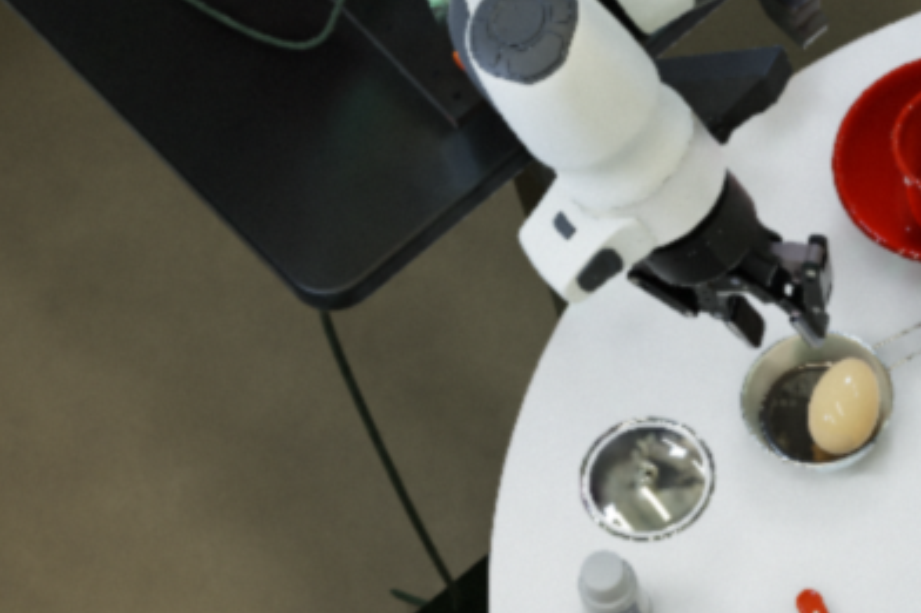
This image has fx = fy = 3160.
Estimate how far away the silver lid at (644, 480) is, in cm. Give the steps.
Physical span ≈ 7.6 cm
Endpoints: (590, 480), (704, 480)
Apparent span = 704 − 590 = 114 px
Depth = focal length × physical span / apparent span = 3160 × 7.6 / 114 = 210.7 cm
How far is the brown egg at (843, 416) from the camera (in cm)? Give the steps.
Physical span ≈ 6.2 cm
Endpoints: (843, 359), (843, 453)
Apparent span = 453 − 359 = 94 px
Depth = focal length × physical span / apparent span = 3160 × 6.2 / 94 = 208.4 cm
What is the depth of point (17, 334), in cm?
311.0
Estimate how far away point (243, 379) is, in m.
3.03
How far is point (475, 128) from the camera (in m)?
2.12
